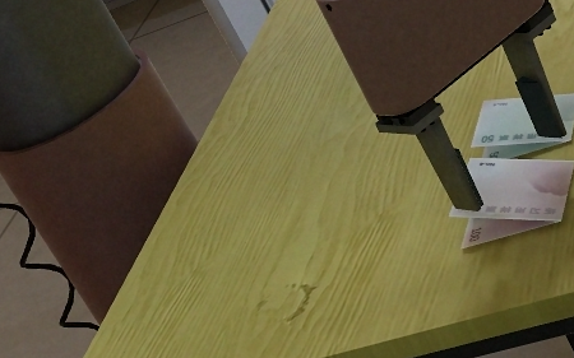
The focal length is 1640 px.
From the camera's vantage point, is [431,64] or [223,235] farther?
[223,235]

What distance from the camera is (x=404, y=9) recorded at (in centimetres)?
97.8

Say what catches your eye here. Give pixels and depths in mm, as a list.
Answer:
- pink banknote (533,194): 1114 mm

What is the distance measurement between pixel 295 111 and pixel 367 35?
1.620ft

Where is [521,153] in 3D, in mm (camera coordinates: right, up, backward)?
(169, 18, -1188)

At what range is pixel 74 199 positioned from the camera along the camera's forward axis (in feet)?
4.941

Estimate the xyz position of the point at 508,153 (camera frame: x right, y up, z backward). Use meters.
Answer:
(0.161, 0.019, -1.197)

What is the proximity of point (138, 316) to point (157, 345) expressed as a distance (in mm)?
61

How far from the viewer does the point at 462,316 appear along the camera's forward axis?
3.435 feet

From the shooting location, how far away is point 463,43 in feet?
3.306

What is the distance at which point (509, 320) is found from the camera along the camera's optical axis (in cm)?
103.3

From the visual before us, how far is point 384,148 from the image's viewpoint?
1.311m

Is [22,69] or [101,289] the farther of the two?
[101,289]

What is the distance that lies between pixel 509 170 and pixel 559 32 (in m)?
0.234

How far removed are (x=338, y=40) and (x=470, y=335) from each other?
21.1 centimetres

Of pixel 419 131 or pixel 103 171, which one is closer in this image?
pixel 419 131

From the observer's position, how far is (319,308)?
1.143m

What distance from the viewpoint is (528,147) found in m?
1.191
